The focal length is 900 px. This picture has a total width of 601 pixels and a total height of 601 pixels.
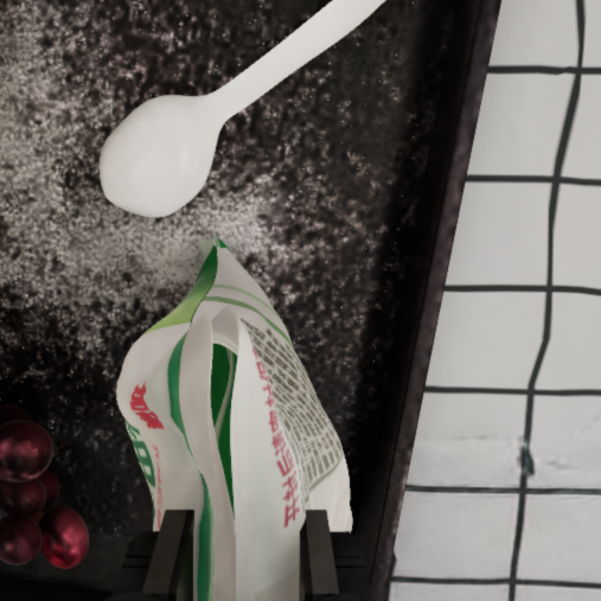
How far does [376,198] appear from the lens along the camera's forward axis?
0.996 feet

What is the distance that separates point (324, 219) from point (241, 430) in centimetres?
13.9

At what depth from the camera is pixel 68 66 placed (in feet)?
0.956

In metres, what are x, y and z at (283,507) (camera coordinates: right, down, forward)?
(-0.003, 0.043, 0.187)

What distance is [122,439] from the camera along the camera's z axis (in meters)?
0.325

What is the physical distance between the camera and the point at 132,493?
1.083ft

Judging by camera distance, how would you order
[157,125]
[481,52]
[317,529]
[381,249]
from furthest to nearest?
[381,249] > [157,125] > [481,52] > [317,529]

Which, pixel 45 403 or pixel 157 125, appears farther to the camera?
pixel 45 403

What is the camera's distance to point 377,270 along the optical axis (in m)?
0.310

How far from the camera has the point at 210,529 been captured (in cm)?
19.4

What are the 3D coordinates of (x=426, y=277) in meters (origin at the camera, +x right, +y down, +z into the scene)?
(0.039, -0.007, 0.280)

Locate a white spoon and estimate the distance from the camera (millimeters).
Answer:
[159, 139], 286 millimeters

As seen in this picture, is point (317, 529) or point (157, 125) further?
point (157, 125)

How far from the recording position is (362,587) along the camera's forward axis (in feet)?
0.598

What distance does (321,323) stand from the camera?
315 millimetres

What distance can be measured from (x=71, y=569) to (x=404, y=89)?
21.3cm

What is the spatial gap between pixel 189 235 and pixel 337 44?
8.1 centimetres

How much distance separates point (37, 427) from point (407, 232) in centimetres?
14.0
